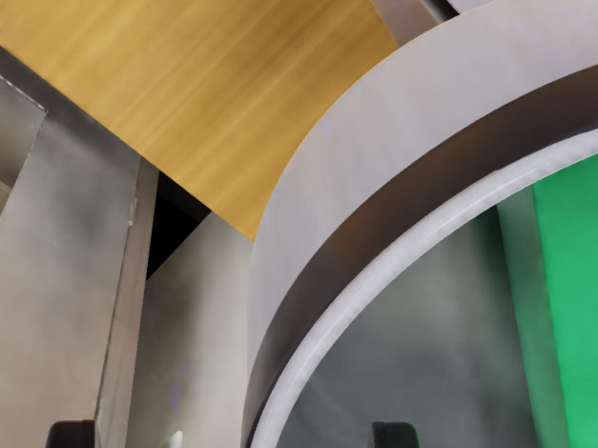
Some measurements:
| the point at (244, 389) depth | 77.6 centimeters |
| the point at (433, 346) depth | 17.9 centimeters |
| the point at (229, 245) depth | 100.8 centimeters |
